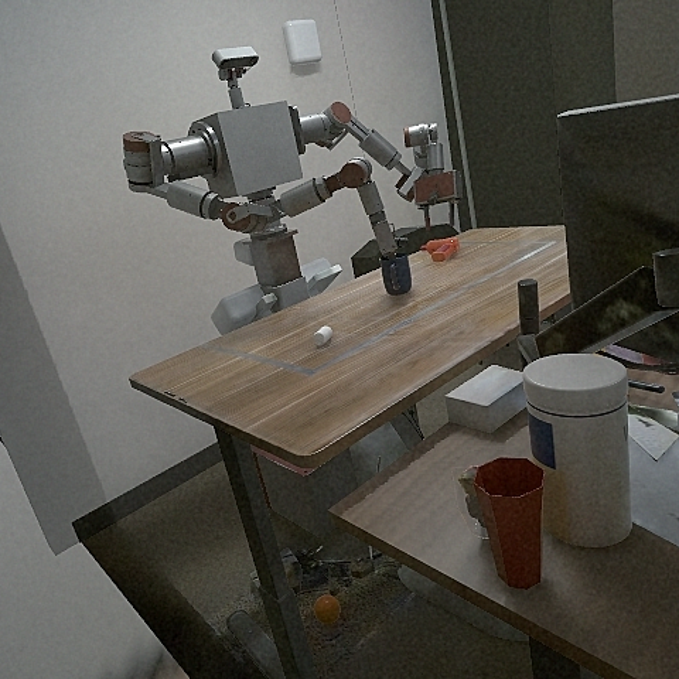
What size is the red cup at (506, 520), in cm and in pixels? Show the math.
Real size ≈ 14.9 cm
Edge pixels: (505, 583), (509, 457)
Size in pixels = √((509 - 505)² + (583 - 457)²) = 126 px
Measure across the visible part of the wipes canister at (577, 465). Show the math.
Real size ≈ 23.6 cm
Edge pixels: (574, 353), (580, 545)
Size in pixels = √((580 - 574)² + (545 - 353)²) = 192 px
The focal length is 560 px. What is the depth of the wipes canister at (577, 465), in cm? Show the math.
Depth = focal length · real size / size in pixels = 560 · 23.6 / 192 = 68.8 cm
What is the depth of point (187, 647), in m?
1.69
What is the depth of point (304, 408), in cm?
103.1
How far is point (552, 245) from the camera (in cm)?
171.9
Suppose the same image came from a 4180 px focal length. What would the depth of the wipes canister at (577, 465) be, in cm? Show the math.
Depth = focal length · real size / size in pixels = 4180 · 23.6 / 192 = 513.8 cm
